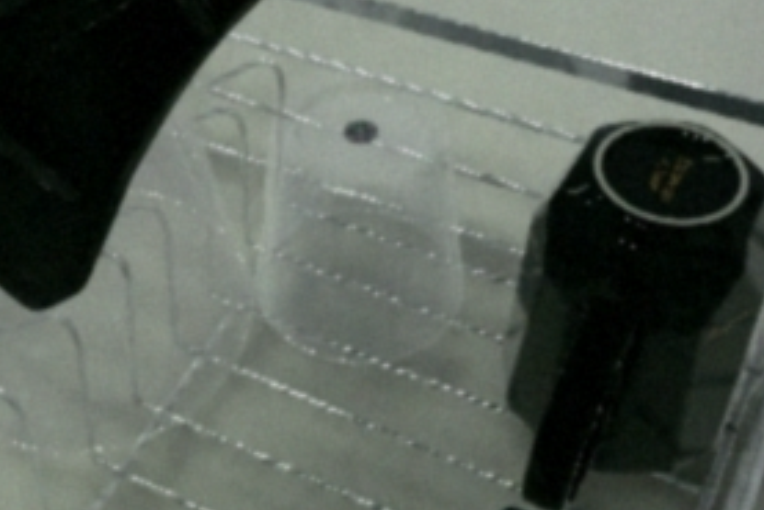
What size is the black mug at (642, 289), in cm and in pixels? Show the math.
True span: about 12.8 cm
Edge pixels: (597, 471), (685, 121)
Span in pixels = sqrt((685 - 597)^2 + (471 - 121)^2) = 361 px
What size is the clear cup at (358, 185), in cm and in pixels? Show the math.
True span: about 11.3 cm
Edge pixels: (358, 69), (358, 363)
Span in pixels = 363 - 69 = 294 px
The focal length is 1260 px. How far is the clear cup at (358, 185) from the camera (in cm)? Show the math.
Depth = focal length * true span / span in pixels = 1260 * 11.3 / 294 = 48.4 cm
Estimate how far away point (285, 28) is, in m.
0.69
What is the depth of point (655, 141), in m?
0.41
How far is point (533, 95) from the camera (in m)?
0.63
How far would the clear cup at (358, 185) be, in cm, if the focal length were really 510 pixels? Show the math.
Depth = focal length * true span / span in pixels = 510 * 11.3 / 294 = 19.6 cm
